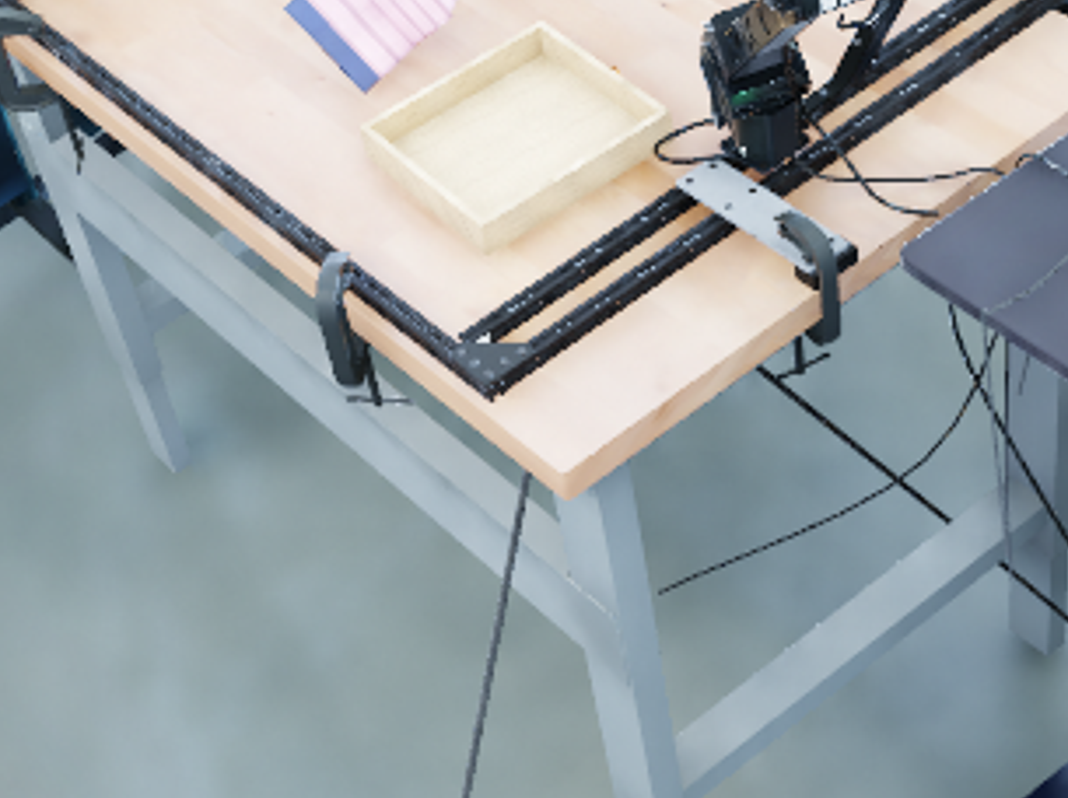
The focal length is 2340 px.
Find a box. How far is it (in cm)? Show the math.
Position in the image: (512, 103)
Endpoints: (417, 195), (619, 71)
Span in the image = √((619 - 417)² + (195 - 71)²) = 237 px
Actual span ≈ 24.5 cm
Depth = focal length · actual span / span in the image = 2340 · 24.5 / 237 = 241.9 cm
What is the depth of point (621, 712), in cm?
243.7
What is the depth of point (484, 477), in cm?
244.8
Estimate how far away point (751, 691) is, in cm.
263.0
